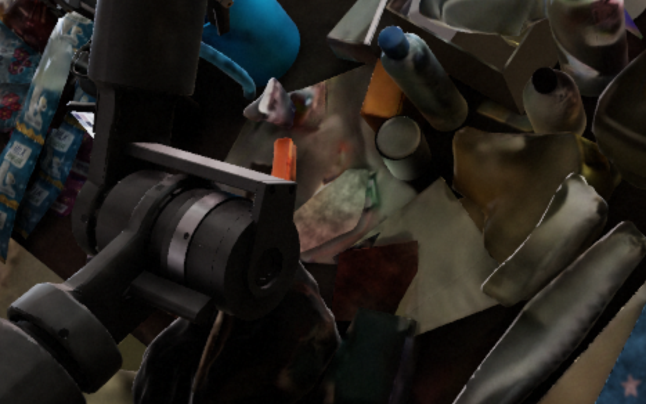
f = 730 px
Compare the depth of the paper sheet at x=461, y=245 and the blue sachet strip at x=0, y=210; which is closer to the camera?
Pretty sure it's the paper sheet.
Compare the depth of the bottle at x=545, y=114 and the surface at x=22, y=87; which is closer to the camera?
Pretty sure it's the bottle at x=545, y=114.
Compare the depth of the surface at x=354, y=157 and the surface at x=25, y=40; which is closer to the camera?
Pretty sure it's the surface at x=354, y=157.
